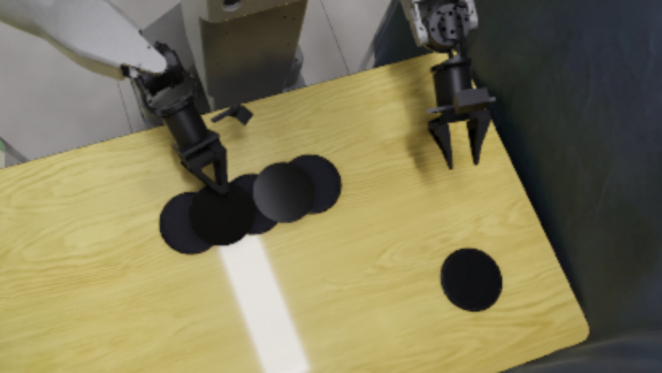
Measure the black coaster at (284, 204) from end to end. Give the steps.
True size ~ 11.3 cm
Edge pixels: (252, 192), (314, 192)
Size in pixels = 314 - 252 = 62 px
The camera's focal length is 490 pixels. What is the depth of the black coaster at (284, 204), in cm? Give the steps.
Depth = focal length * true size / size in pixels = 490 * 11.3 / 62 = 89.3 cm
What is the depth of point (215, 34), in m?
0.792
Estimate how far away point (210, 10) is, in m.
0.634
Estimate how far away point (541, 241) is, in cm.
91.1
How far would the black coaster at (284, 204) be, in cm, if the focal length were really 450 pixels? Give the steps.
Depth = focal length * true size / size in pixels = 450 * 11.3 / 62 = 82.0 cm
